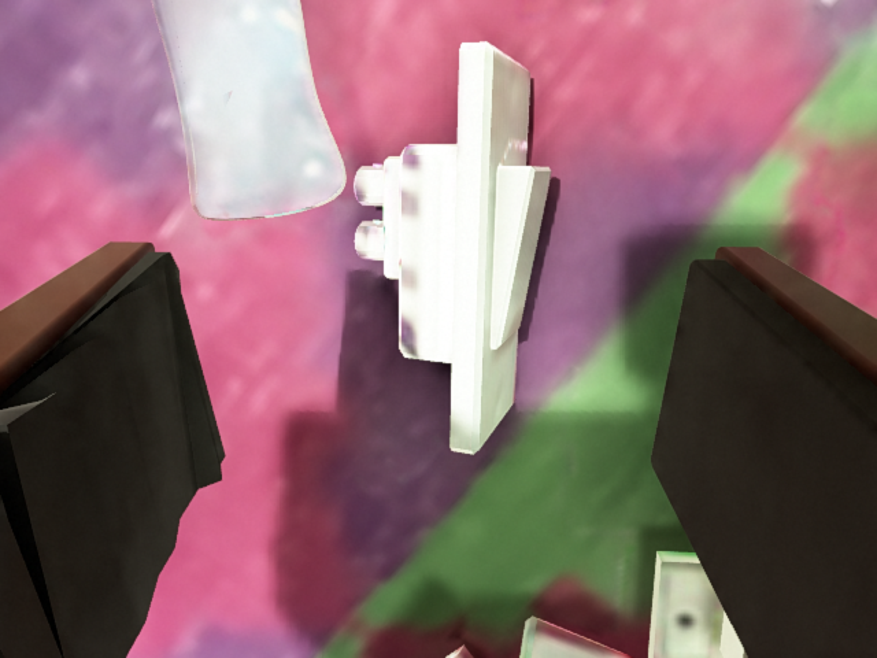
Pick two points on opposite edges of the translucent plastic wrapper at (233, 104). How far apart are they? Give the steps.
True span ≈ 2.1 cm
Endpoints: (180, 115), (315, 88)
Span in the image = √((315 − 180)² + (115 − 88)²) = 138 px
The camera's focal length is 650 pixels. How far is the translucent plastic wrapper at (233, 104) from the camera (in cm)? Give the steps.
Distance from the camera = focal length × true span ÷ span in the image = 650 × 2.1 ÷ 138 = 9.9 cm
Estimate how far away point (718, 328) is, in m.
0.058
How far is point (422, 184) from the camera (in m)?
0.089
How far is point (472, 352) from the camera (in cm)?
9.0
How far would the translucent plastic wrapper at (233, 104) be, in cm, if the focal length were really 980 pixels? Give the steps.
Distance from the camera = focal length × true span ÷ span in the image = 980 × 2.1 ÷ 138 = 14.9 cm
